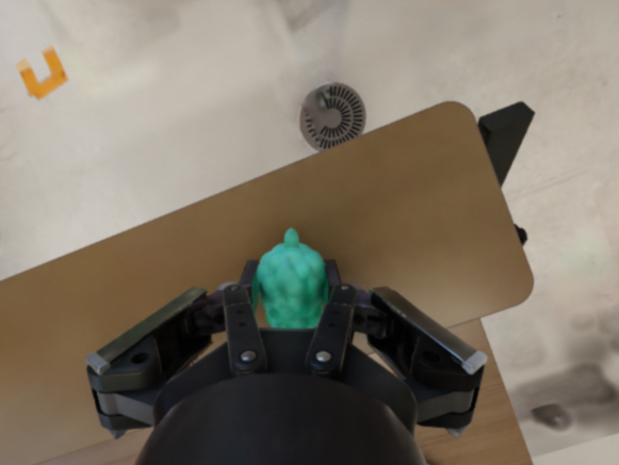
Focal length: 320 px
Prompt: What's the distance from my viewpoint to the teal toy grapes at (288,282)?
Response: Approx. 17.1 cm.

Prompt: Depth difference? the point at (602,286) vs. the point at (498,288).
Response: Approx. 81.1 cm.

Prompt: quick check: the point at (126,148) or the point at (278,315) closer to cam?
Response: The point at (278,315).

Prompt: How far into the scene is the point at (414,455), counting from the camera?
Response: Approx. 6.8 cm.

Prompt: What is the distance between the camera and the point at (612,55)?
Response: Approx. 98.4 cm.

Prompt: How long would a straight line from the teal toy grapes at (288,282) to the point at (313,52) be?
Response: Approx. 104.0 cm.

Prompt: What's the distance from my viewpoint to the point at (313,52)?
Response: Approx. 101.6 cm.

